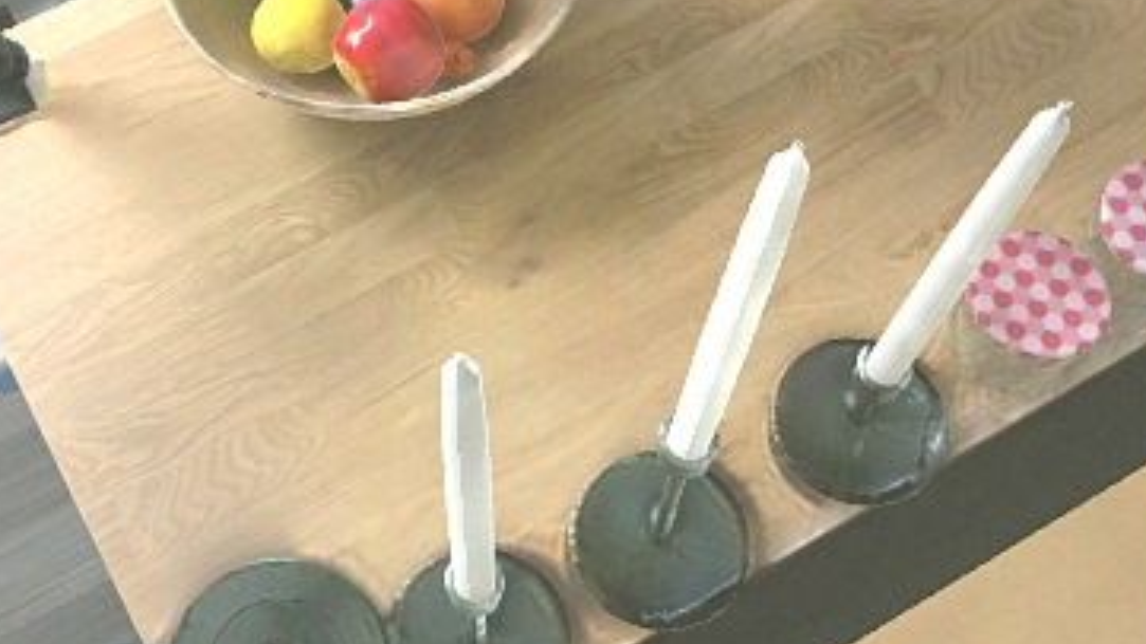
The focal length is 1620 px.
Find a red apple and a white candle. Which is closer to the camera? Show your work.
Red apple: pixel (376, 39), depth ~ 113.2 cm
White candle: pixel (709, 360), depth ~ 77.4 cm
Compare the depths: 77.4 < 113.2
Answer: white candle
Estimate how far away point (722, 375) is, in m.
0.783
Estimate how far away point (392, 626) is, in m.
1.045
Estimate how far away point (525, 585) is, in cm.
105.3
